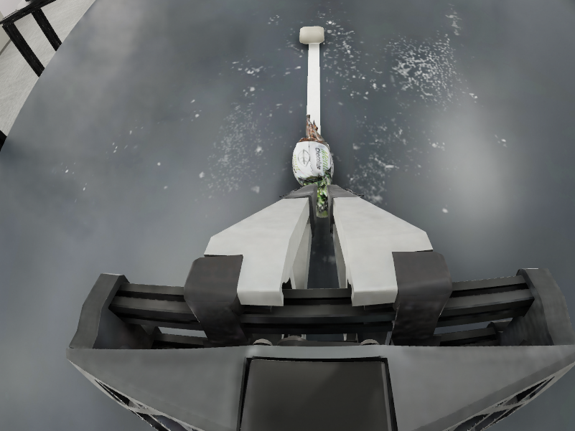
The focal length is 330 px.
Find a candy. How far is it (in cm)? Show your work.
Pixel: (313, 153)
Edges: (292, 166), (333, 166)
Span in the image = 333 - 292 = 41 px
True span ≈ 2.2 cm
Distance = focal length · true span / span in the image = 330 · 2.2 / 41 = 17.7 cm
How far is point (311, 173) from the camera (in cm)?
16.7
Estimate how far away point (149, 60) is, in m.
0.24
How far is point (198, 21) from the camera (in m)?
0.27
